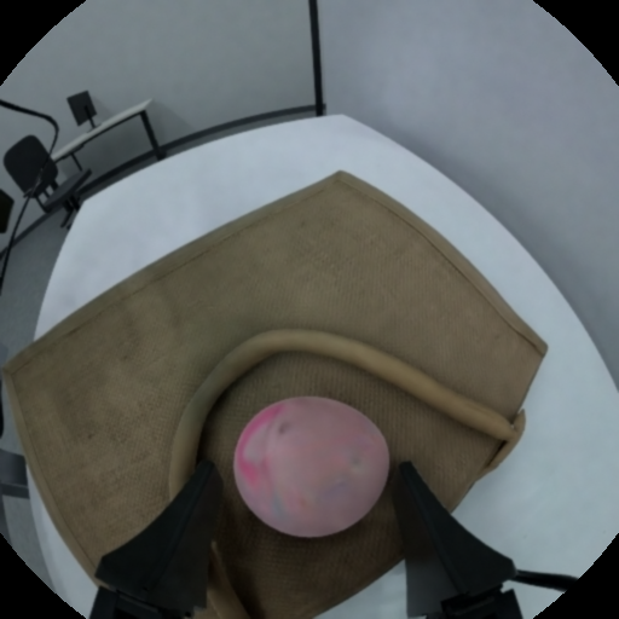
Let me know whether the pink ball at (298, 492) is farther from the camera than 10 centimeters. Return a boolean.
false

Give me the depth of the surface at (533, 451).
about 13.3 centimeters

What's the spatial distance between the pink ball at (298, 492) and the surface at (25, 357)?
about 22.7 centimeters

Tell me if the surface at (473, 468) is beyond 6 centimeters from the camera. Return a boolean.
true

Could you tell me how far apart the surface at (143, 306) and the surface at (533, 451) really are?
about 32.5 centimeters

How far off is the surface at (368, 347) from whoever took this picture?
about 14.6 centimeters

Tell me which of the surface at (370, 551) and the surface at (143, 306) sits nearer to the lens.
the surface at (370, 551)

